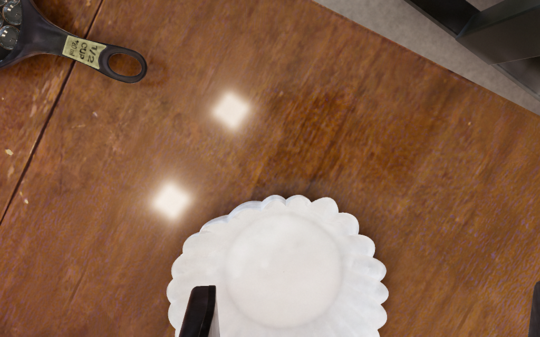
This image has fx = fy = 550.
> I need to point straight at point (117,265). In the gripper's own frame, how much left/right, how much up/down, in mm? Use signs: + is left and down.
[+141, +96]
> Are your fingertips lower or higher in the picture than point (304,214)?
lower
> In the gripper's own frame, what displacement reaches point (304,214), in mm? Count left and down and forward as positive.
[-2, +53, +244]
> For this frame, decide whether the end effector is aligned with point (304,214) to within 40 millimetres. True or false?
false
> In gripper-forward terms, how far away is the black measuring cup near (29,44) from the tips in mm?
236
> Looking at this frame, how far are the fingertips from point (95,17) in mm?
327
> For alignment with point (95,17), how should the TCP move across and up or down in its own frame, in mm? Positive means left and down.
[+152, -91]
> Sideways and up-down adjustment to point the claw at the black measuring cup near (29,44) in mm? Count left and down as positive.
[+187, -71]
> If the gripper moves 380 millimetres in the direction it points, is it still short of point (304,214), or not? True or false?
false
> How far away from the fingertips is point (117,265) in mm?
305
